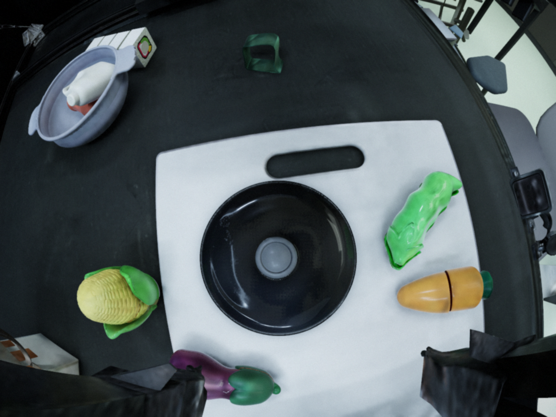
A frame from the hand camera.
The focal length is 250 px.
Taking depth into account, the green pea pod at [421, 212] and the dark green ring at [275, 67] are 7.3 inches apart.
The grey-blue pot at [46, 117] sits 7.2 inches from the camera.
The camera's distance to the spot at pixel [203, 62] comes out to 9.2 inches.
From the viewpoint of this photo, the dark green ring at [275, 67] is 8.7 inches away.
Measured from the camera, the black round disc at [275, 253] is 6.1 inches away.
